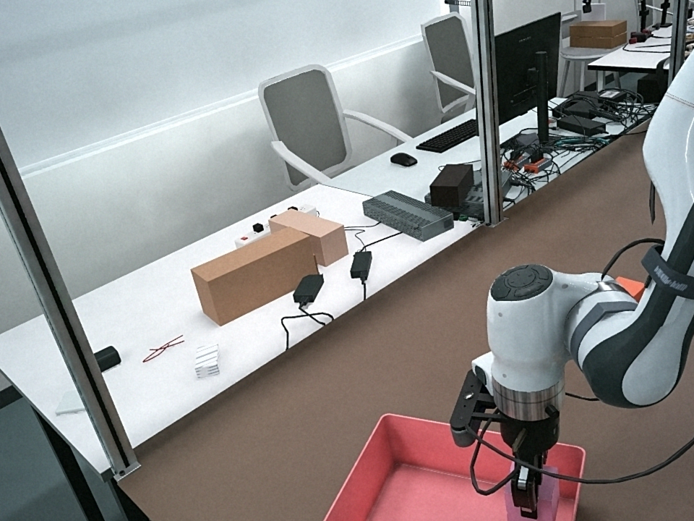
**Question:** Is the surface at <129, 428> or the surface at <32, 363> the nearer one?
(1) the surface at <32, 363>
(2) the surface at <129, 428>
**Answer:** (2) the surface at <129, 428>

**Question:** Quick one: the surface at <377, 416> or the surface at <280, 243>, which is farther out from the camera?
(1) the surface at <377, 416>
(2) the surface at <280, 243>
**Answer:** (2) the surface at <280, 243>

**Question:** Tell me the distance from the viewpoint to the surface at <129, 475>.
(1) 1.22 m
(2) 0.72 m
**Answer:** (1) 1.22 m

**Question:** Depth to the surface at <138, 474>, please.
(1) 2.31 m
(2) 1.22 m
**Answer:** (2) 1.22 m

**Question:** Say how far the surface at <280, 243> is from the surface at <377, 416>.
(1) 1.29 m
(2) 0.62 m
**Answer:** (2) 0.62 m

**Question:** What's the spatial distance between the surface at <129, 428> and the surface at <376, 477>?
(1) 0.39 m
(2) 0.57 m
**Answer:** (2) 0.57 m

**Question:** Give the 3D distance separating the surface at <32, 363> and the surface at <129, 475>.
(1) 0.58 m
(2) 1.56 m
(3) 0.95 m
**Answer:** (1) 0.58 m

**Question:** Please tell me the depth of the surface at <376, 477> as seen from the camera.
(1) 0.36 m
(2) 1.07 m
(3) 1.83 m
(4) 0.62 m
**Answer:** (2) 1.07 m

